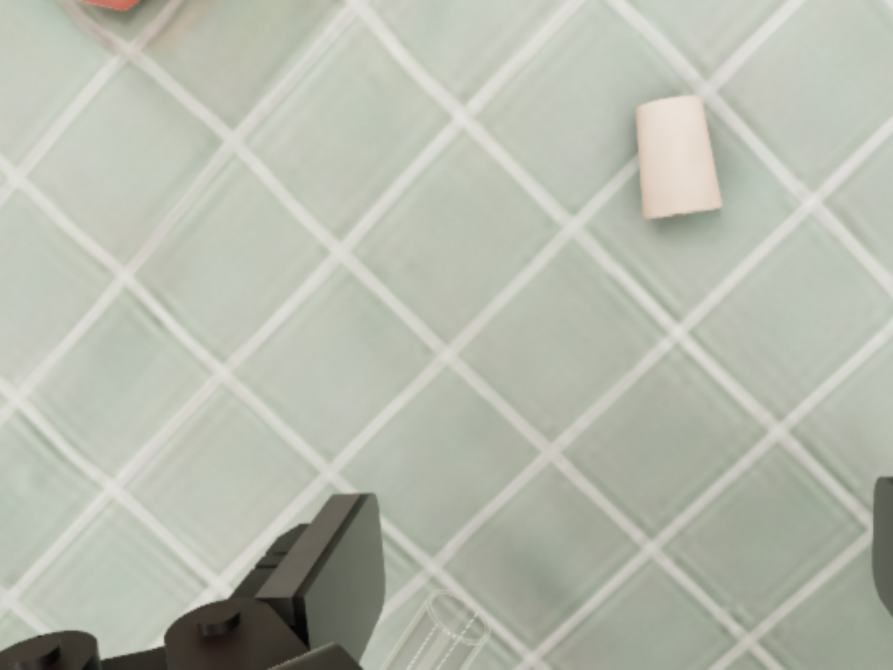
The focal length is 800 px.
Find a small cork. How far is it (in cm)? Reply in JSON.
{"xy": [690, 169], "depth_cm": 18.7}
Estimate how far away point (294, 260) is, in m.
0.21
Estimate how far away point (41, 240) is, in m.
0.21
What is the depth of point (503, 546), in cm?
22.4
